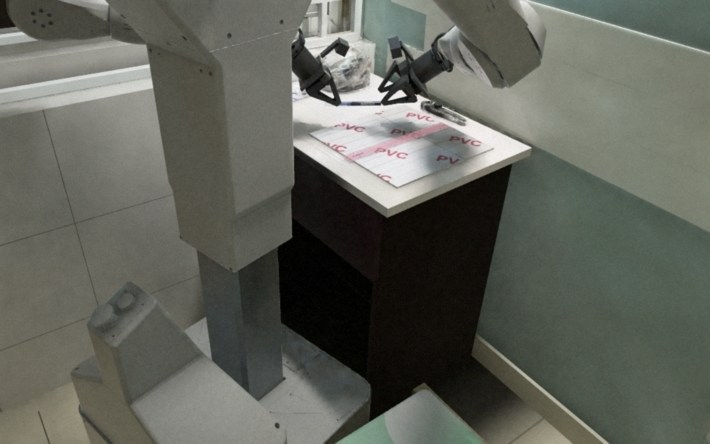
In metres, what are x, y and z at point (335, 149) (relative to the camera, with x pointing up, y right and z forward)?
(0.161, -0.042, 1.290)

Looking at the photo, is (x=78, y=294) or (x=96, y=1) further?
(x=78, y=294)

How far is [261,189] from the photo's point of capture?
1019 millimetres

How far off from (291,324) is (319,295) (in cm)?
16.5

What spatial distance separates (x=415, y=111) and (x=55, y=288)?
1.03 m

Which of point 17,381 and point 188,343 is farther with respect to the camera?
point 17,381

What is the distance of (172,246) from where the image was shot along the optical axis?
164.6 centimetres

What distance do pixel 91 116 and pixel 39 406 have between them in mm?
827

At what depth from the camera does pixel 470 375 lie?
173.9 cm

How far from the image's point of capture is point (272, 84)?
3.090 feet

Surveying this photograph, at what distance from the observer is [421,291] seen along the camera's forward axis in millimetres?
1395

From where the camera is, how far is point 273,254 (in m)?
1.17

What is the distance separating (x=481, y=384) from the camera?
1.71 metres

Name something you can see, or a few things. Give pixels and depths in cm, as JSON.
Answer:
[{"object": "pink plastic ruler", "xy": [433, 127], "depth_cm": 139.9}, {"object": "white board", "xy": [403, 168], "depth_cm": 123.0}]

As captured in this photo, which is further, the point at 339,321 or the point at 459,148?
the point at 339,321

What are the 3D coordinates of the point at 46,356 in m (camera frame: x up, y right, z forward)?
(-0.362, -0.832, 1.570)

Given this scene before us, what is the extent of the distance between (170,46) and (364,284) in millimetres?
1189

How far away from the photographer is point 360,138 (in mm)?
1341
